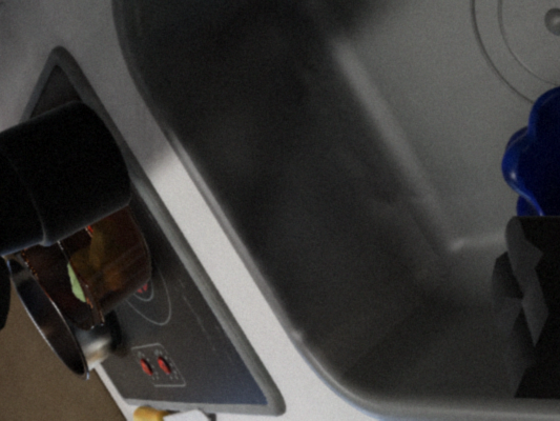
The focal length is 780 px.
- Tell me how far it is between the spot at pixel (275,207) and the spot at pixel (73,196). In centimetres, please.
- 18.3 cm
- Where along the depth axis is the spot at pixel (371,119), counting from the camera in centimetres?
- 30.3 cm
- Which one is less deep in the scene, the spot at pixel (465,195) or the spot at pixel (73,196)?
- the spot at pixel (73,196)
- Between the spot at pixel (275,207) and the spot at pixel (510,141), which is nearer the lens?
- the spot at pixel (510,141)
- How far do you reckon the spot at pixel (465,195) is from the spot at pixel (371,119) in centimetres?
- 4.7 cm
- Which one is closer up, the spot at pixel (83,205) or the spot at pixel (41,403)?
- the spot at pixel (83,205)
